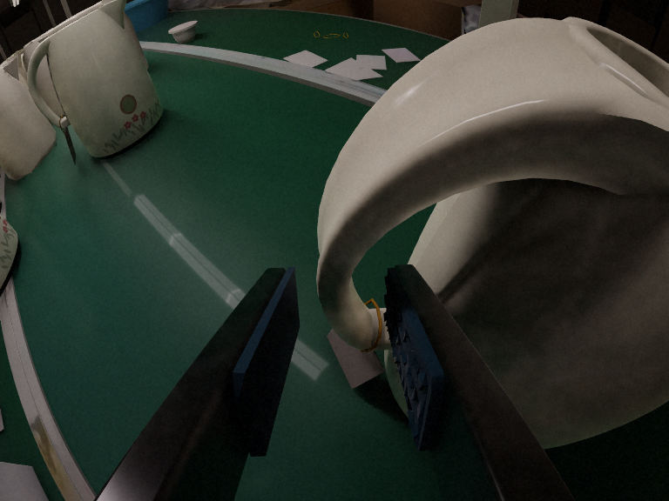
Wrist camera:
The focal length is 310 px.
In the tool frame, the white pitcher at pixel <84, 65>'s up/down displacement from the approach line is 19.3 cm up.
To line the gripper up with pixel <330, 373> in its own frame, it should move 0.7 cm left and 9.7 cm down.
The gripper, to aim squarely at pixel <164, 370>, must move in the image down.
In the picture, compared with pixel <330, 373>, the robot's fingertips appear higher.
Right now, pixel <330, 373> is 13.1 cm from the gripper tips.
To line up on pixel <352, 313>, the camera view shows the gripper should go down.
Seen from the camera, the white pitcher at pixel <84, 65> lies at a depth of 25.0 cm.
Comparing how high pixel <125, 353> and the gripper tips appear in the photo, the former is lower.
